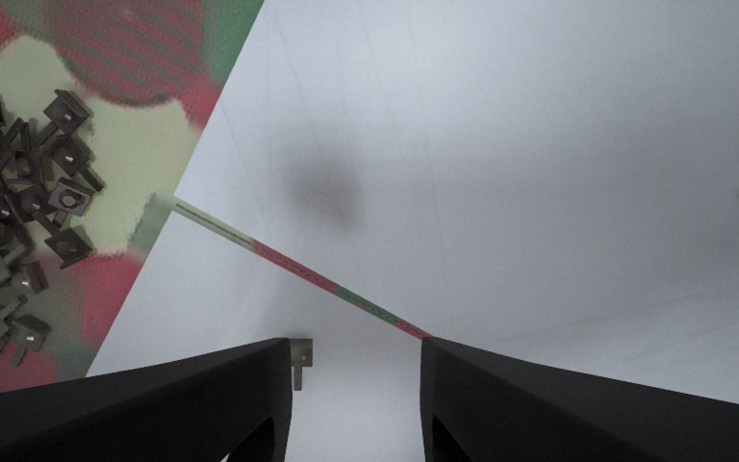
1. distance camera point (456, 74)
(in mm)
110
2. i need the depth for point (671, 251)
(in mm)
121
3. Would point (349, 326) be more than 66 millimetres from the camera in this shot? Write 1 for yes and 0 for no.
1
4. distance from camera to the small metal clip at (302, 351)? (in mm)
120
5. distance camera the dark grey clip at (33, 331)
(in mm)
118
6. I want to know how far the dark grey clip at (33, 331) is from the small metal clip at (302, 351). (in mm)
72
